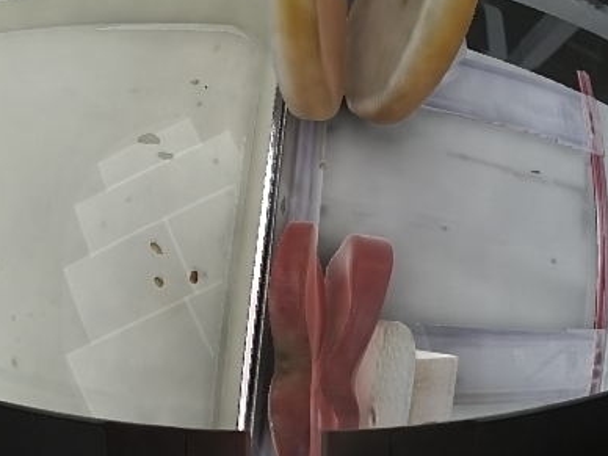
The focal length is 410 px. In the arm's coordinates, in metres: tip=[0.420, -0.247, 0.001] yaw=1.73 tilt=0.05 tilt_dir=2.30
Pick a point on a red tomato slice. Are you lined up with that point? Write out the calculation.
Red tomato slice: at (295, 270)
Spot straight below the gripper: (285, 439)
Gap right in the picture ≈ 0.003 m
Gap up in the picture ≈ 0.047 m
Picture right, in the arm's axes = (cos(yaw), sin(yaw)) = (cos(1.73), sin(1.73)) = (-0.159, 0.987)
Picture up, in the arm's axes = (-sin(yaw), cos(yaw)) = (-0.987, -0.159)
Move = gap right × picture right + gap up × picture up = 0.003 × (-0.159, 0.987) + 0.047 × (-0.987, -0.159) = (-0.047, -0.005) m
New position = tip + move = (0.420, -0.247) + (-0.047, -0.005) = (0.373, -0.252) m
Distance to move = √((-0.047)² + (-0.005)²) = 0.047 m
Lined up (within 0.02 m)? 0.047 ≥ 0.02, so no
